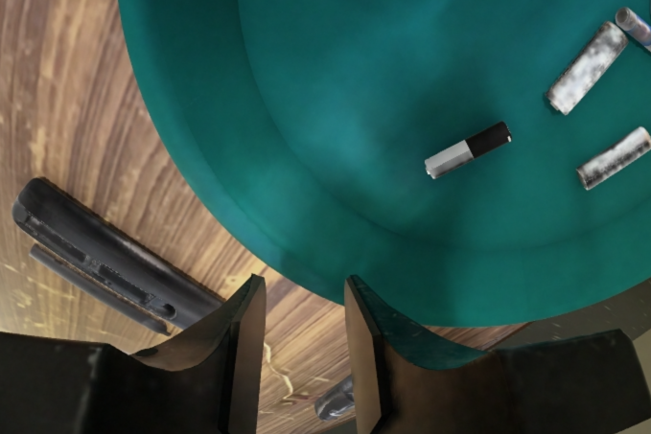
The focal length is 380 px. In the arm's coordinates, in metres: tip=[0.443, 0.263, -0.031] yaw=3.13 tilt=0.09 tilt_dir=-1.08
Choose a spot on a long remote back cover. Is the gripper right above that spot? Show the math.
Long remote back cover: at (127, 308)
Spot straight below the gripper: (307, 171)
Offset right in the image ≈ -0.152 m
Offset up in the image ≈ -0.146 m
Image right, in the arm's axes = (cos(yaw), sin(yaw)) = (cos(3.13), sin(3.13)) = (-1.000, 0.012)
Image up, in the arm's axes = (-sin(yaw), cos(yaw)) = (-0.012, -1.000)
Move = offset right × image right + offset up × image up = -0.152 × (-1.000, 0.012) + (-0.146) × (-0.012, -1.000) = (0.154, 0.144) m
Target = tip + move = (0.443, 0.263) + (0.154, 0.144) = (0.597, 0.407) m
Length of the move = √(0.154² + 0.144²) = 0.211 m
Lined up (within 0.02 m)? 0.211 ≥ 0.02, so no
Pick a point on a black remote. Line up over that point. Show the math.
Black remote: at (88, 242)
Spot straight below the gripper: (307, 171)
Offset right in the image ≈ -0.138 m
Offset up in the image ≈ -0.047 m
Image right, in the arm's axes = (cos(yaw), sin(yaw)) = (cos(3.13), sin(3.13)) = (-1.000, 0.012)
Image up, in the arm's axes = (-sin(yaw), cos(yaw)) = (-0.012, -1.000)
Move = offset right × image right + offset up × image up = -0.138 × (-1.000, 0.012) + (-0.047) × (-0.012, -1.000) = (0.139, 0.045) m
Target = tip + move = (0.443, 0.263) + (0.139, 0.045) = (0.582, 0.308) m
Length of the move = √(0.139² + 0.045²) = 0.146 m
Lined up before moving (within 0.02 m)? 0.146 ≥ 0.02, so no
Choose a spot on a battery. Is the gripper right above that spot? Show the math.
Battery: at (596, 65)
Spot straight below the gripper: (307, 171)
Offset right in the image ≈ 0.125 m
Offset up in the image ≈ 0.078 m
Image right, in the arm's axes = (cos(yaw), sin(yaw)) = (cos(3.13), sin(3.13)) = (-1.000, 0.012)
Image up, in the arm's axes = (-sin(yaw), cos(yaw)) = (-0.012, -1.000)
Move = offset right × image right + offset up × image up = 0.125 × (-1.000, 0.012) + 0.078 × (-0.012, -1.000) = (-0.126, -0.076) m
Target = tip + move = (0.443, 0.263) + (-0.126, -0.076) = (0.317, 0.187) m
Length of the move = √((-0.126)² + (-0.076)²) = 0.147 m
Lined up (within 0.02 m)? 0.147 ≥ 0.02, so no
